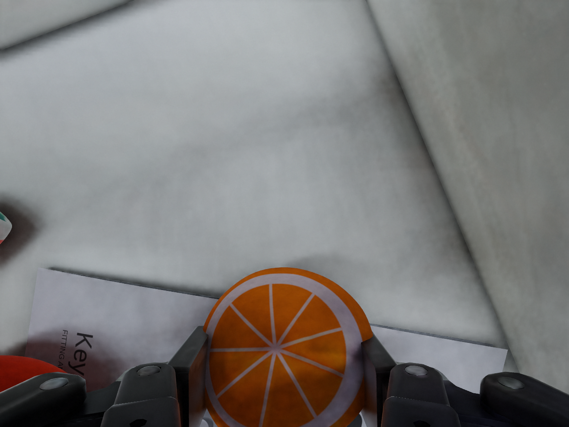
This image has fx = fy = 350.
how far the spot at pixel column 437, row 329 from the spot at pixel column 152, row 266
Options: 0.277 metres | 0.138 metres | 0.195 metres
0.138 metres
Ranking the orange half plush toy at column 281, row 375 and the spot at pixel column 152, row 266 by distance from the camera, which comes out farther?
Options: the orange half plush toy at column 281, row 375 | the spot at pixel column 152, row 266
the spot at pixel column 152, row 266
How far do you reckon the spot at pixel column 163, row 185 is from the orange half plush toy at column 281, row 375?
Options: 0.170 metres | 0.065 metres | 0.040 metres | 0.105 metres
0.105 metres
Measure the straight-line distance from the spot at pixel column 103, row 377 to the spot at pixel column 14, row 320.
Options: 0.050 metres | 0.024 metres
0.050 metres
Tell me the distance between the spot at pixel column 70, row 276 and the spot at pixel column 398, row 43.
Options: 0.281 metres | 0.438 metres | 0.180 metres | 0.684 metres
0.180 metres
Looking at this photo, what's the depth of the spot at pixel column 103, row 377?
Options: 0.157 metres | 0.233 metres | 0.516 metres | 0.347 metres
0.157 metres
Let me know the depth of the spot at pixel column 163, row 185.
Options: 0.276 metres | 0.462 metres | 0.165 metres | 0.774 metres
0.165 metres
